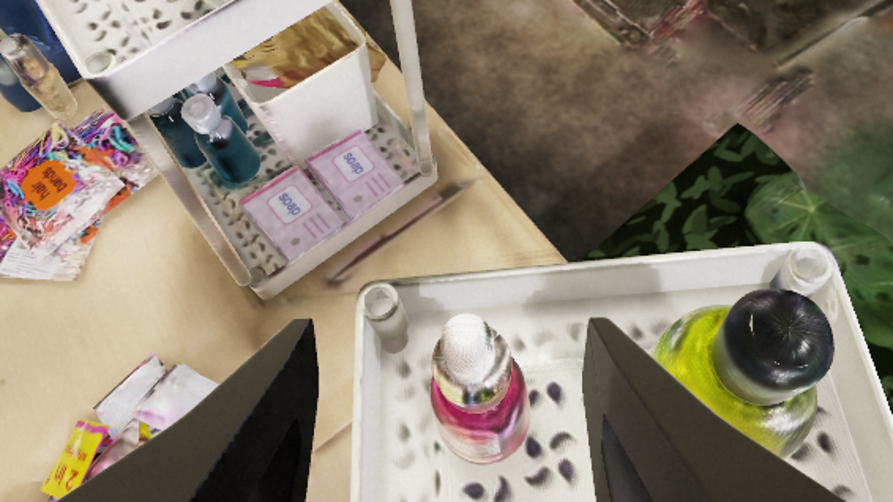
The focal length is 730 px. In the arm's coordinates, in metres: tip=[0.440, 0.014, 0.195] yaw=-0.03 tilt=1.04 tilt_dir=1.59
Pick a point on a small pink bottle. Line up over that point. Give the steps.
Small pink bottle: at (470, 370)
Going straight down, the gripper lands at: (493, 487)
Offset right in the picture ≈ -0.002 m
Offset up in the picture ≈ 0.017 m
Picture right, in the arm's axes = (cos(yaw), sin(yaw)) = (cos(-0.03), sin(-0.03)) = (1.000, -0.030)
Picture up, in the arm's axes = (-sin(yaw), cos(yaw)) = (0.030, 1.000)
Move = offset right · picture right + offset up · picture up = -0.002 · (1.000, -0.030) + 0.017 · (0.030, 1.000) = (-0.001, 0.017) m
Goal = tip + move = (0.440, 0.014) + (-0.001, 0.017) = (0.439, 0.031) m
Length of the move = √((-0.001)² + 0.017²) = 0.017 m
Lined up already (within 0.02 m)? 0.017 < 0.02, so yes
